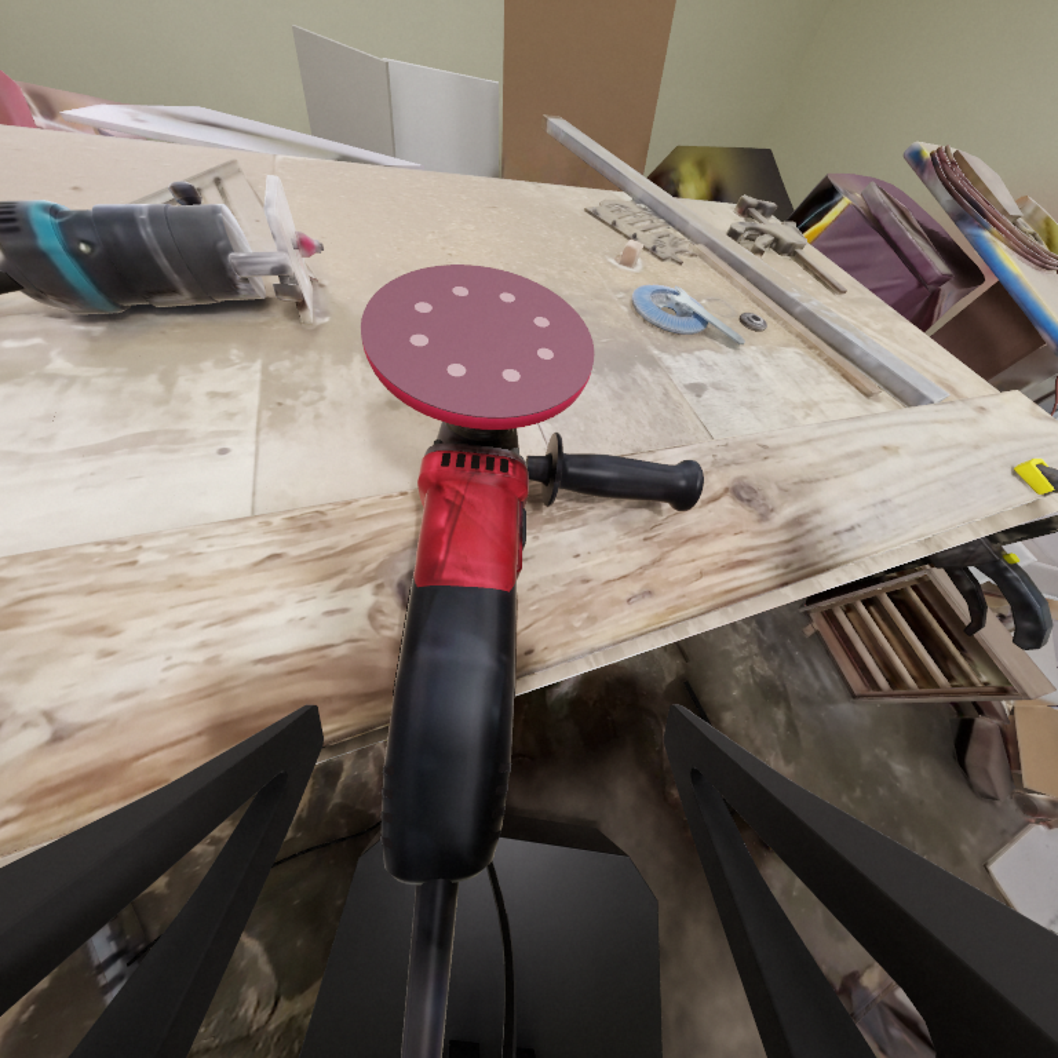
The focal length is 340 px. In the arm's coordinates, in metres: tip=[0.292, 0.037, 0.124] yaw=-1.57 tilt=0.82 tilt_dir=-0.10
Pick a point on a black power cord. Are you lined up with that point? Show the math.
Black power cord: at (507, 1040)
Spot straight below the gripper: (488, 720)
Gap right in the image ~ 0.024 m
Gap up in the image ~ -0.141 m
Image right, in the arm's axes = (cos(yaw), sin(yaw)) = (cos(-1.57), sin(-1.57)) = (0.001, -1.000)
Image up, in the arm's axes = (-sin(yaw), cos(yaw)) = (1.000, 0.001)
Move = gap right * image right + gap up * image up = 0.024 * (0.001, -1.000) + (-0.141) * (1.000, 0.001) = (-0.141, -0.024) m
New position = tip + move = (0.292, 0.037) + (-0.141, -0.024) = (0.151, 0.013) m
Distance to move = sqrt((-0.141)**2 + (-0.024)**2) = 0.143 m
Lined up (within 0.02 m)? 0.143 >= 0.02, so no
